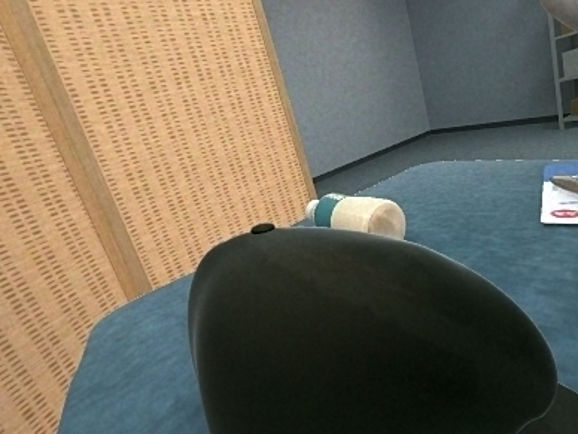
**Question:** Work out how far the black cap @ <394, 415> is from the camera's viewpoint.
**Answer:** The black cap @ <394, 415> sits about 12.6cm away.

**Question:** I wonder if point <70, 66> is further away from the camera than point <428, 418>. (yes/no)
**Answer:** yes

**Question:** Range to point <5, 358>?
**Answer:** 59.4cm.

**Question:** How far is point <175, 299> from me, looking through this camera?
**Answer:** Maybe 42.4cm.

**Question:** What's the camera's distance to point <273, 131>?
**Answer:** The camera is 91.2cm from point <273, 131>.

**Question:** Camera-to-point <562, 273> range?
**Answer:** 24.2cm, roughly.

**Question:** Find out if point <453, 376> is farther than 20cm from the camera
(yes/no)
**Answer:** no

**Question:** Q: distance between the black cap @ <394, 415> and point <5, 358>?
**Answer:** It comes to 73.1cm.

